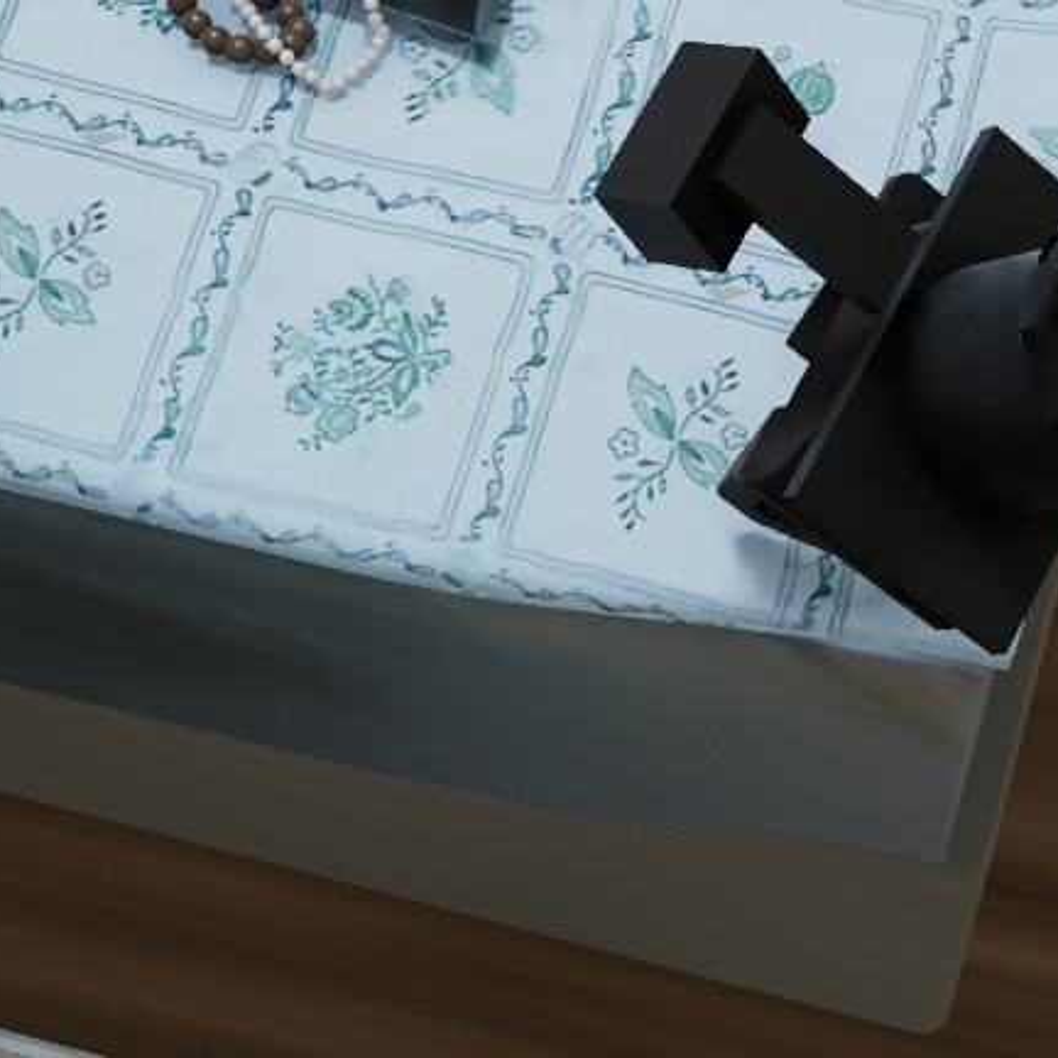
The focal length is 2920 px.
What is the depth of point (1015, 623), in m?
0.661
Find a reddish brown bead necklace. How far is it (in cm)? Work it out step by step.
Location: (241, 55)
Opposite edges: (169, 8), (272, 65)
Size in the image = √((272 − 169)² + (65 − 8)²) = 118 px
Actual size ≈ 3.4 cm
Distance from the camera = focal length × actual size / size in the image = 2920 × 3.4 / 118 = 84.1 cm
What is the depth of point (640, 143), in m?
0.619
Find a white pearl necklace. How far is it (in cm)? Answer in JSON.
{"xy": [368, 55], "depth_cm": 79.5}
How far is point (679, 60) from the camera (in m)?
0.629
